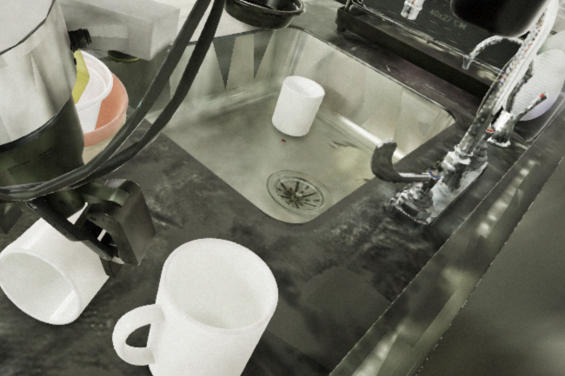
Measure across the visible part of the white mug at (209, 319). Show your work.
True span ≈ 7.4 cm
Endpoints: (159, 287), (254, 348)
Span in the image = √((254 - 159)² + (348 - 287)²) = 113 px
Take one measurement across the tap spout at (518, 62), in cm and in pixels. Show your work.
True span ≈ 19.1 cm
Endpoints: (462, 151), (558, 2)
Span in the image = √((558 - 462)² + (151 - 2)²) = 177 px
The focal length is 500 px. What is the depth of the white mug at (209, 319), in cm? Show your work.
Depth = focal length · true span / span in the image = 500 · 7.4 / 113 = 32.7 cm
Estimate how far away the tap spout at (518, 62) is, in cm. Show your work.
Depth = focal length · true span / span in the image = 500 · 19.1 / 177 = 54.0 cm
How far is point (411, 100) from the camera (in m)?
0.94
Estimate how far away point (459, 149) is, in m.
0.63
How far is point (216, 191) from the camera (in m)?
0.55
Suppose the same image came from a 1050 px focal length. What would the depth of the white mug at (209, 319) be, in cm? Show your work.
Depth = focal length · true span / span in the image = 1050 · 7.4 / 113 = 68.8 cm
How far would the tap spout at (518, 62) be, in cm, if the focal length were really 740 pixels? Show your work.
Depth = focal length · true span / span in the image = 740 · 19.1 / 177 = 79.9 cm
